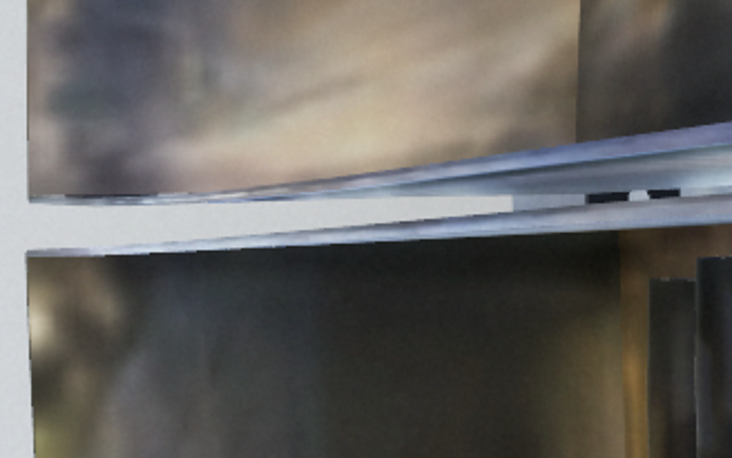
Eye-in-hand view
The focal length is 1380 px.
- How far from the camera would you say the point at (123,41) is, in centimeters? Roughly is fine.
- 30 centimeters
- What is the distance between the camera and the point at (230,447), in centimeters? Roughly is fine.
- 30 centimeters
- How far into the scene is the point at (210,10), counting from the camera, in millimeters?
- 303 millimeters
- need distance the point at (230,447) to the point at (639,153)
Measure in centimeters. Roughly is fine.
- 20 centimeters
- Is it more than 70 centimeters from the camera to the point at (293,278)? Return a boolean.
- False
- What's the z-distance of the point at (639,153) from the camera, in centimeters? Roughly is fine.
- 11 centimeters
